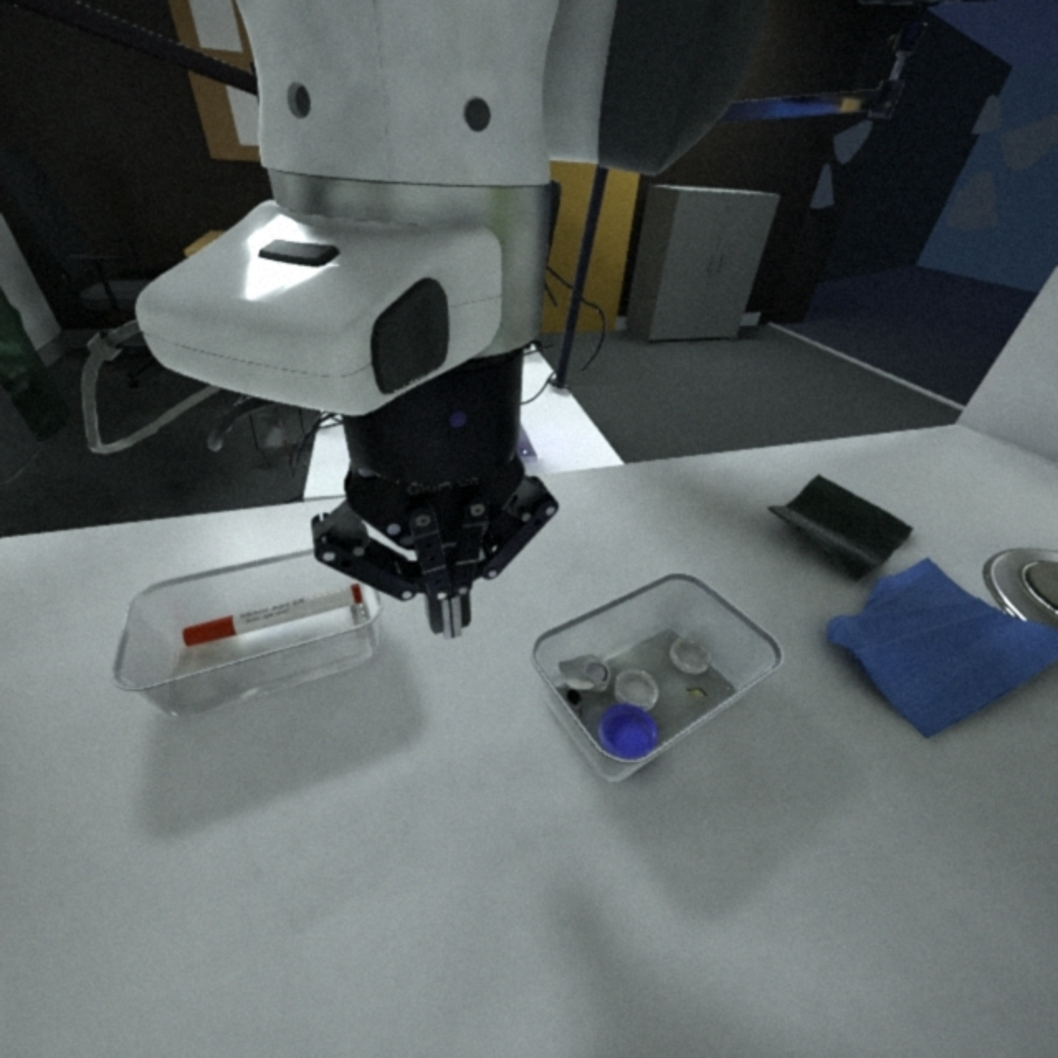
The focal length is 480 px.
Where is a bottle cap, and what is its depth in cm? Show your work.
Pixel: (645, 696)
Edges: (615, 682), (657, 694)
Size in pixels = √((657 - 615)² + (694 - 682)²) = 44 px
Physical size ≈ 3.3 cm
Distance from the camera = focal length × physical size / size in pixels = 480 × 3.3 / 44 = 36.0 cm
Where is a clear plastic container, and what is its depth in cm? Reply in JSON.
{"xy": [729, 673], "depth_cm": 39.3}
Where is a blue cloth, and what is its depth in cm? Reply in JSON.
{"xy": [908, 622], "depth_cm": 44.2}
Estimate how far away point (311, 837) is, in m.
0.287
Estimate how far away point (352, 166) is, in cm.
12.0
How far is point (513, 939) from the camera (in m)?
0.255
